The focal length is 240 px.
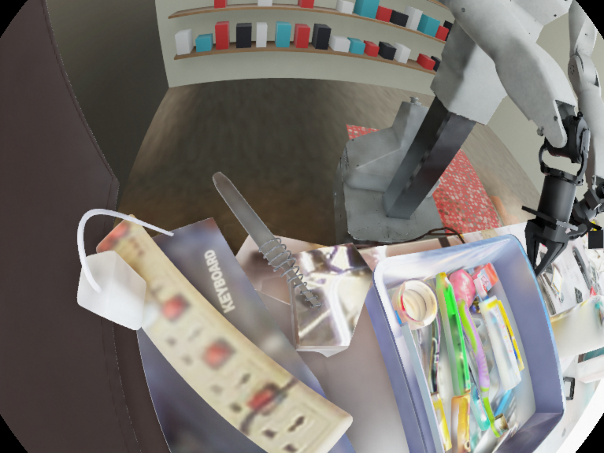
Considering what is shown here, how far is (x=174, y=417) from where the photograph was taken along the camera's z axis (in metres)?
0.144

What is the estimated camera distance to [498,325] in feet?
0.692

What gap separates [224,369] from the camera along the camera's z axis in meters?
0.154

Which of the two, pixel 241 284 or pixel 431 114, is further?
pixel 431 114

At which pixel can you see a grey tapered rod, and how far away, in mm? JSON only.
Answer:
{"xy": [259, 234], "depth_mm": 213}

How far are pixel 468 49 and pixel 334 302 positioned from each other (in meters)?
0.679

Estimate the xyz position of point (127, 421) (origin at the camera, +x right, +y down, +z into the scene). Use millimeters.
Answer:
(-157, 176, 130)

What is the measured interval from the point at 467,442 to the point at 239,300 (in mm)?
287

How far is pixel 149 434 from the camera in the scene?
0.467 feet

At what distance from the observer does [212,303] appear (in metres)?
0.207

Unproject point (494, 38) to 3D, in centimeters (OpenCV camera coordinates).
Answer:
(30.1, -29.3, 21.4)

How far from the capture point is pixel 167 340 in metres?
0.158

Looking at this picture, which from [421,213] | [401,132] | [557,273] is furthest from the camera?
[421,213]

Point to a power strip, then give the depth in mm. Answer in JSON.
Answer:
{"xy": [212, 356], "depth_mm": 158}

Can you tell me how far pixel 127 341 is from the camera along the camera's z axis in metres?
0.190

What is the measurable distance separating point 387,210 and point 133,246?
988 millimetres

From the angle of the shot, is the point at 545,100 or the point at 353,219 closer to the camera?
the point at 545,100

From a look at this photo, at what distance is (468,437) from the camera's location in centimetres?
14.4

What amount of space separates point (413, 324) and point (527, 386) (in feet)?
0.795
